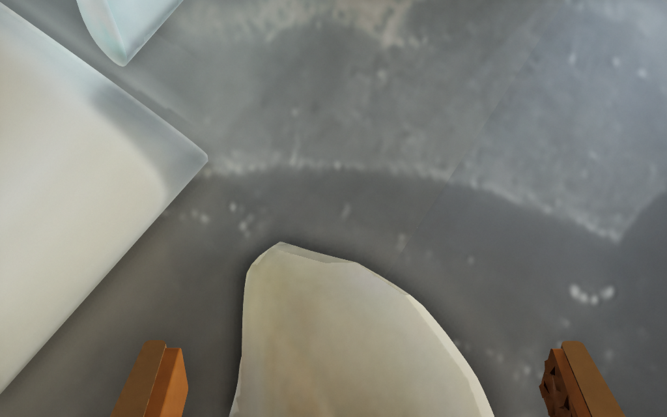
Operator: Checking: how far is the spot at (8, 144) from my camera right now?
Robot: 0.12 m
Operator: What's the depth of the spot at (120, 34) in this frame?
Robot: 0.15 m
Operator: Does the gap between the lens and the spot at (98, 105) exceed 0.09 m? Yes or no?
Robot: yes
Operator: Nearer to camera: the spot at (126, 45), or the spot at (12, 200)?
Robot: the spot at (12, 200)
